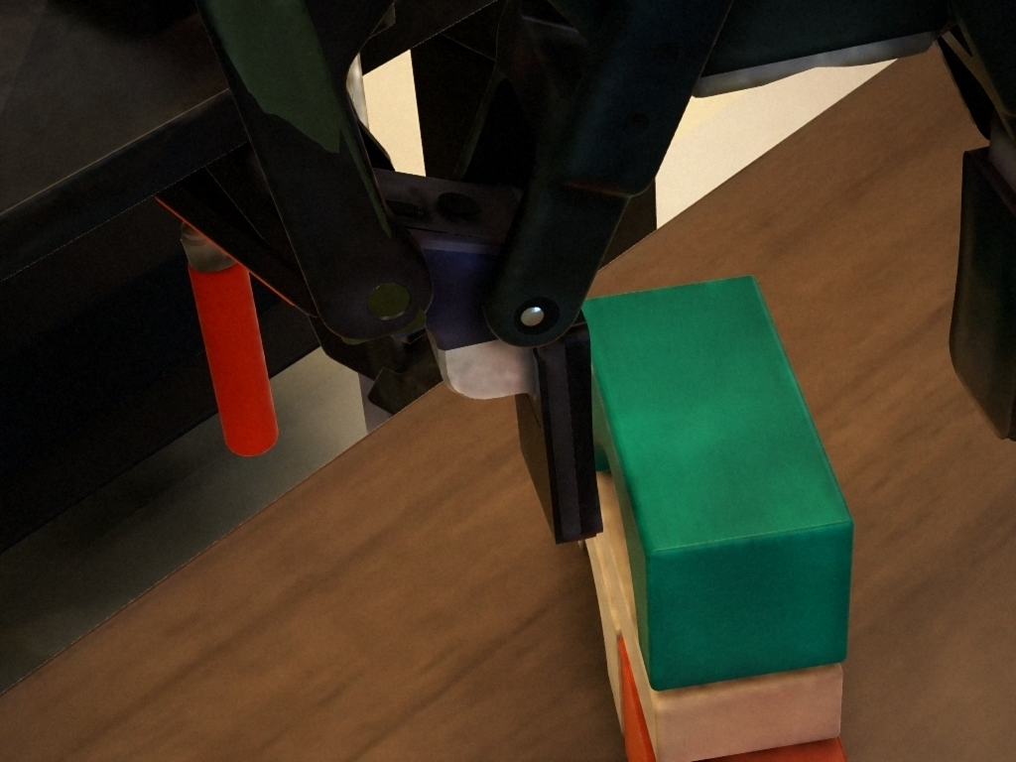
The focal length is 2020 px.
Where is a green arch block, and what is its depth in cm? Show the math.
Position in the image: (716, 542)
Opposite edges: (617, 496), (829, 462)
Size in pixels = sqrt((829 - 617)**2 + (496 - 462)**2) = 215 px
True size ~ 3.1 cm
Depth = focal length * true size / size in pixels = 2020 * 3.1 / 215 = 29.1 cm
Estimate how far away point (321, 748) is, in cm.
35.2
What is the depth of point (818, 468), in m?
0.289
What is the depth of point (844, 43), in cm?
23.7
